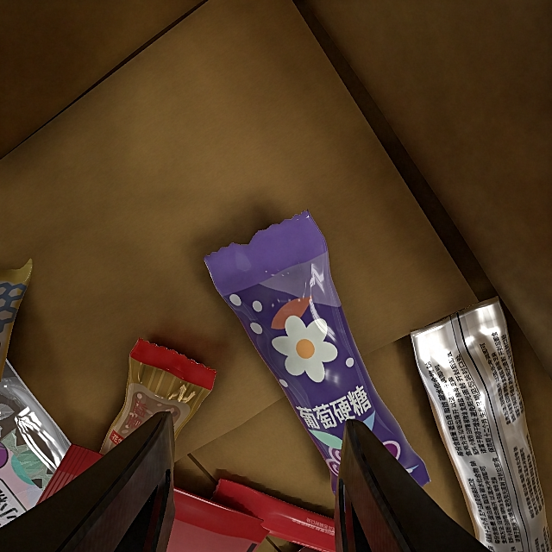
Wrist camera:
how far is the hand from the spot at x=247, y=483 at the finger tips
The distance separating the spot at x=247, y=483 from the fingertips is 3.4 inches.

how far is the hand from the silver stick pack located at x=470, y=410 at the finger tips
The distance separating the silver stick pack located at x=470, y=410 from the fingertips is 3.5 inches.

how far is the hand from the spot at x=316, y=177 at the finger tips
The distance separating the spot at x=316, y=177 from the fingertips is 3.2 inches.

how far is the hand from the spot at x=300, y=40 at the finger tips
The distance separating the spot at x=300, y=40 from the fingertips is 4.5 inches.

